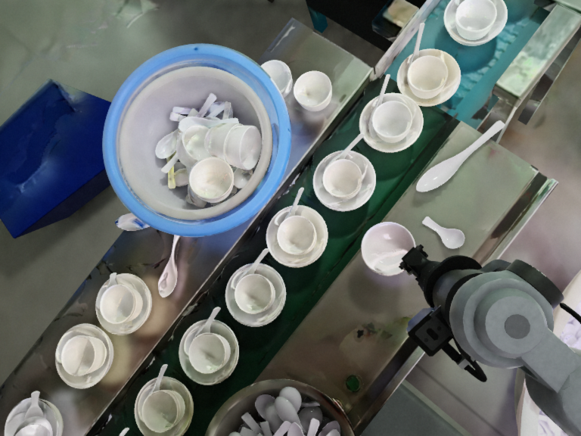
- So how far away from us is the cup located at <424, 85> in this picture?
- The depth is 94.9 centimetres.
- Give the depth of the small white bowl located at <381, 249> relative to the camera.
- 84.5 centimetres or so.
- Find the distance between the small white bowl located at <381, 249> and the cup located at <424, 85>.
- I'd say 33.8 centimetres.
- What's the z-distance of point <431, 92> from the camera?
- Roughly 89.7 centimetres.
